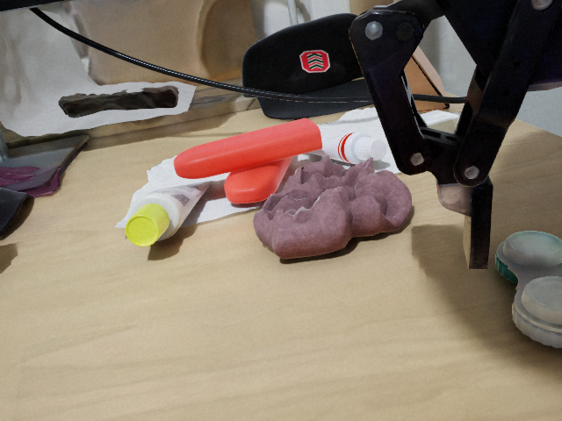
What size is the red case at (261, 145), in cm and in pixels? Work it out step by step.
Real size ≈ 11.1 cm
Edges: (174, 168), (320, 131)
Size in pixels = √((320 - 174)² + (168 - 131)²) = 151 px
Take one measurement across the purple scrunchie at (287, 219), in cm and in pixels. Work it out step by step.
Real size ≈ 9.6 cm
Edges: (254, 228), (400, 179)
Size in pixels = √((400 - 254)² + (228 - 179)²) = 154 px
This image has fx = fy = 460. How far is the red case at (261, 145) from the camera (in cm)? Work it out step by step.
Distance = focal length · real size / size in pixels = 460 · 11.1 / 151 = 33.8 cm
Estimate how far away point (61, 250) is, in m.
0.320
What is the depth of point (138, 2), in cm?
76.7
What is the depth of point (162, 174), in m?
0.421
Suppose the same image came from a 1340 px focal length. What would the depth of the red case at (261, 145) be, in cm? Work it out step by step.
Distance = focal length · real size / size in pixels = 1340 · 11.1 / 151 = 98.5 cm
